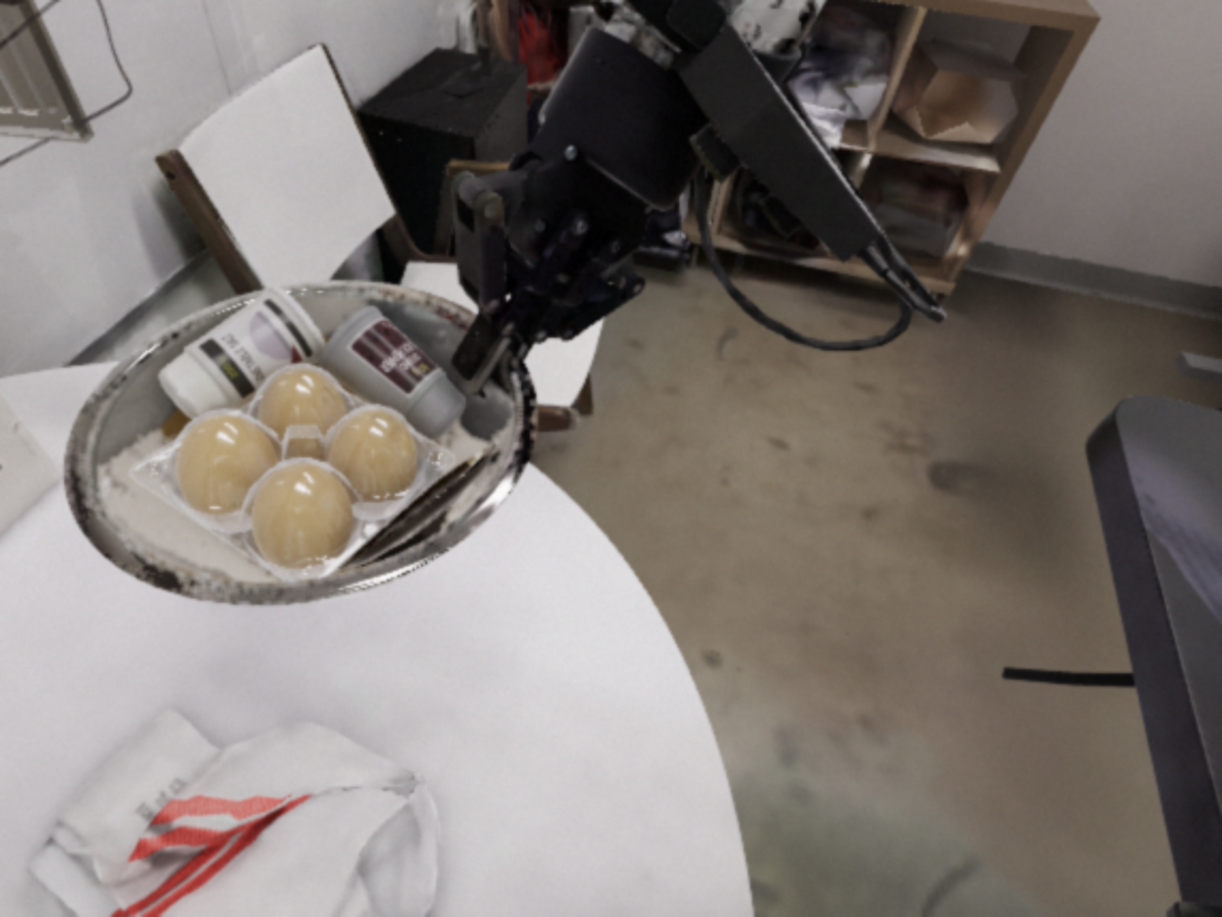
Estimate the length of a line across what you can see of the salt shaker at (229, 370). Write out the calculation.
Actual span ≈ 7.2 cm
Edge pixels: (179, 407), (307, 314)
Apparent span = √((307 − 179)² + (407 − 314)²) = 158 px
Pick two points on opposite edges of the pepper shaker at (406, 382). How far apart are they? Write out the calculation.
Actual span ≈ 7.3 cm
Edge pixels: (337, 329), (455, 420)
Apparent span = √((455 − 337)² + (420 − 329)²) = 149 px
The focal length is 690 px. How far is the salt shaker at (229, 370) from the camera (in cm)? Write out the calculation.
Distance from the camera = focal length × actual span ÷ apparent span = 690 × 7.2 ÷ 158 = 31.4 cm
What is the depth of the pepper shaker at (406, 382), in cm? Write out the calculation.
Distance from the camera = focal length × actual span ÷ apparent span = 690 × 7.3 ÷ 149 = 33.8 cm
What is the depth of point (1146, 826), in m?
1.17
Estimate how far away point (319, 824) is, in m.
0.39
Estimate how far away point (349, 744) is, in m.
0.42
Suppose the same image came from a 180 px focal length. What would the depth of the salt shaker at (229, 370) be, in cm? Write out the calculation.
Distance from the camera = focal length × actual span ÷ apparent span = 180 × 7.2 ÷ 158 = 8.2 cm
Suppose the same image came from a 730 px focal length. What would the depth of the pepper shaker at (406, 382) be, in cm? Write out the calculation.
Distance from the camera = focal length × actual span ÷ apparent span = 730 × 7.3 ÷ 149 = 35.8 cm
